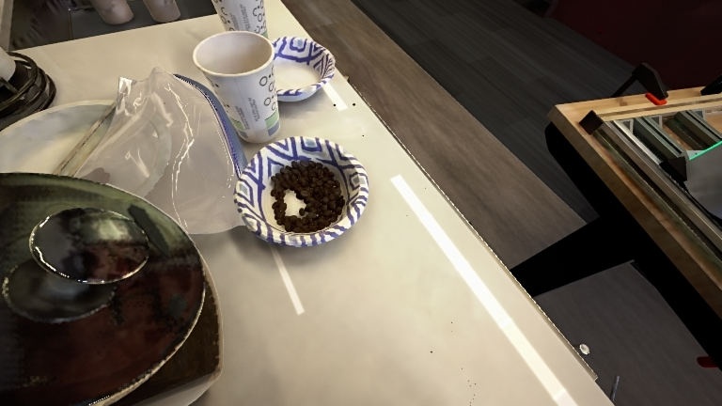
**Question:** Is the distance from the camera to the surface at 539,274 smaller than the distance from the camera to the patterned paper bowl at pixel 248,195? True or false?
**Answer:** False

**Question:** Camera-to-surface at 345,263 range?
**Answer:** 307 millimeters

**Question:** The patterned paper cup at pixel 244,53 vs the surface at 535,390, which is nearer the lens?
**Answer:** The surface at 535,390

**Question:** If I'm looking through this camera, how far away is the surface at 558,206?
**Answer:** 1417 millimeters

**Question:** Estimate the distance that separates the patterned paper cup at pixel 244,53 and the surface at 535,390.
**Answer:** 489 millimeters

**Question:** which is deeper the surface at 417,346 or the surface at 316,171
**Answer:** The surface at 316,171

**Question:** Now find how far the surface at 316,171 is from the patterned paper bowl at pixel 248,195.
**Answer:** 90 millimeters

